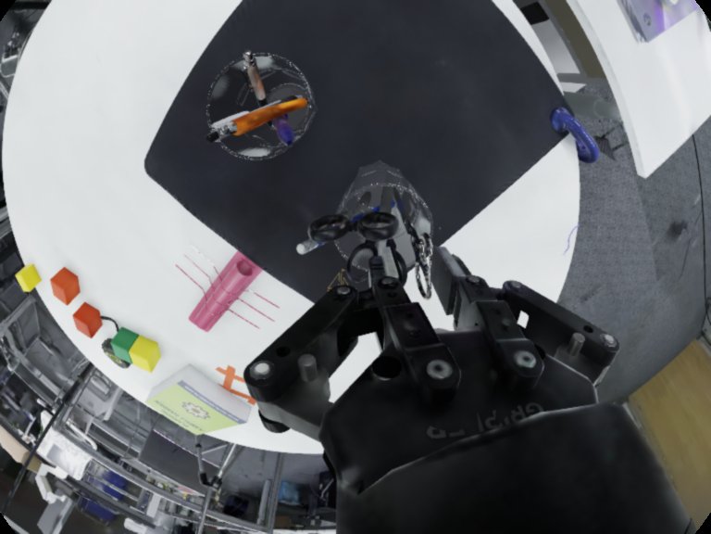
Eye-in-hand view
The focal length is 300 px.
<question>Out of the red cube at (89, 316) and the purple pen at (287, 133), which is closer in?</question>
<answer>The purple pen</answer>
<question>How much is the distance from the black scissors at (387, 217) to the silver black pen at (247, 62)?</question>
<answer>Around 14.5 cm</answer>
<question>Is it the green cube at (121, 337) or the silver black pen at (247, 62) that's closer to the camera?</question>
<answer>The silver black pen</answer>
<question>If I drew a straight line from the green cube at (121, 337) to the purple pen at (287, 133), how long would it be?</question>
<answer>Around 57.7 cm</answer>
